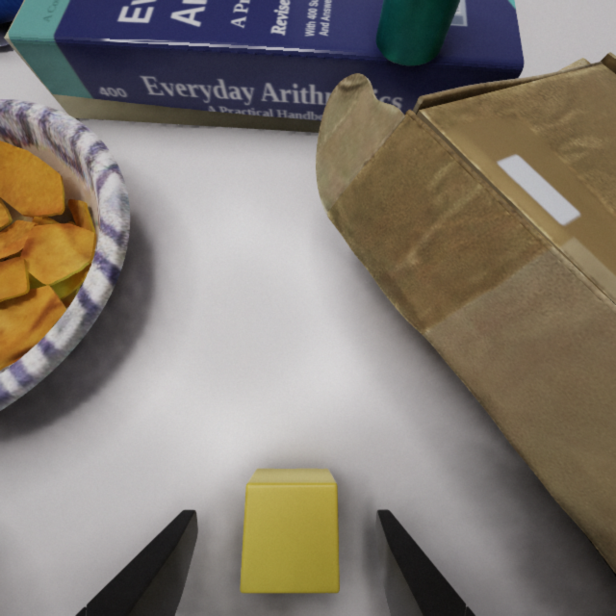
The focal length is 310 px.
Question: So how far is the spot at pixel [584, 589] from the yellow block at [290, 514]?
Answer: 117 mm

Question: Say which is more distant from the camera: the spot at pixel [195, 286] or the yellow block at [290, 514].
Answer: the spot at pixel [195, 286]

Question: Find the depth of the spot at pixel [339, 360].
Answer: 143 mm

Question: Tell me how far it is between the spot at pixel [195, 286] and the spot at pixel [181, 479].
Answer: 85 mm

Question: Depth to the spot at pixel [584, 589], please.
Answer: 117 mm

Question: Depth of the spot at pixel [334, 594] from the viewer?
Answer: 116 mm

